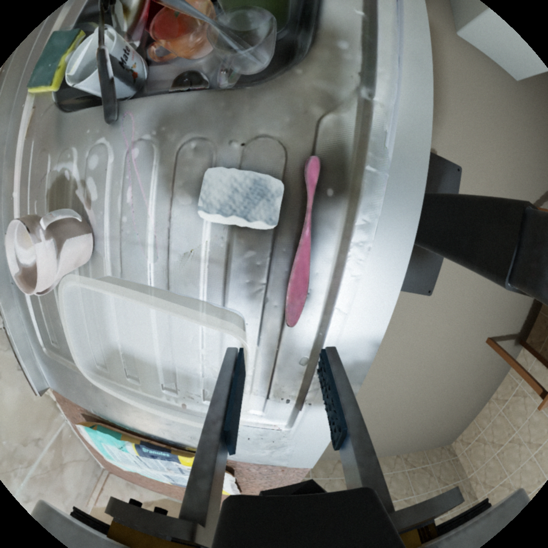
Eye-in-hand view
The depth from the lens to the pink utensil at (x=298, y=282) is 22.0 cm.
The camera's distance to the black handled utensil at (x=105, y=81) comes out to 15.1 cm.
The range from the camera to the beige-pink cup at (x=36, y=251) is 13.3 cm.
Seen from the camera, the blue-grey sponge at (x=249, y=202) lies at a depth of 19.8 cm.
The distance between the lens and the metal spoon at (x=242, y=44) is 19.3 cm.
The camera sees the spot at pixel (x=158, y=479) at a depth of 39.0 cm.
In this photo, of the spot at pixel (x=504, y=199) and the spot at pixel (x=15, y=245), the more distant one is the spot at pixel (x=504, y=199).
